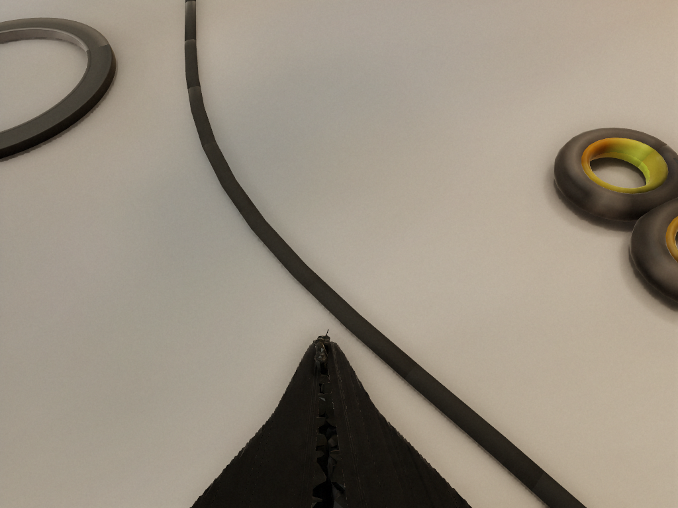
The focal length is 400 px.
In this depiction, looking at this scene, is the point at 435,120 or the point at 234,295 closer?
the point at 234,295

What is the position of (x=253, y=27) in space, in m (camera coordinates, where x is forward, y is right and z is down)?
(0.195, -0.041, -0.110)

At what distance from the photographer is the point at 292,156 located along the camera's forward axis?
0.487ft

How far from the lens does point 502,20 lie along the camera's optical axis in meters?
0.19

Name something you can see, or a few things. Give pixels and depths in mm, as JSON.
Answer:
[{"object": "dark grey ring", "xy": [67, 108], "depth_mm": 160}, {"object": "dark grey strip", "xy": [539, 483], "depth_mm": 90}, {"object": "scissors", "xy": [646, 241], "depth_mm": 114}]

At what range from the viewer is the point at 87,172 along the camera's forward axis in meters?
0.15

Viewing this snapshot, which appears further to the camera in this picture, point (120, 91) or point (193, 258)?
point (120, 91)

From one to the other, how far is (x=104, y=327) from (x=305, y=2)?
184 millimetres

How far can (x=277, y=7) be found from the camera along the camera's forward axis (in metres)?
0.20

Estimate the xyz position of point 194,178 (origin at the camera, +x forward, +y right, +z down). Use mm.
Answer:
(144, -52, -27)

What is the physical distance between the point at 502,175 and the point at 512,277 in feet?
0.13

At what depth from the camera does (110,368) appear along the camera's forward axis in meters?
0.11

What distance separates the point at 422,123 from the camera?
0.16 meters

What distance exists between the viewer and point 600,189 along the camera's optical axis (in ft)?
0.41

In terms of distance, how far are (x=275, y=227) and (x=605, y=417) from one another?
10.4cm

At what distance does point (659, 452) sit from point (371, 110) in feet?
0.45

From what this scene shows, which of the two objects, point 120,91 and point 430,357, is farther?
point 120,91

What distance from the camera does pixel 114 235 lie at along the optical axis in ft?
0.43
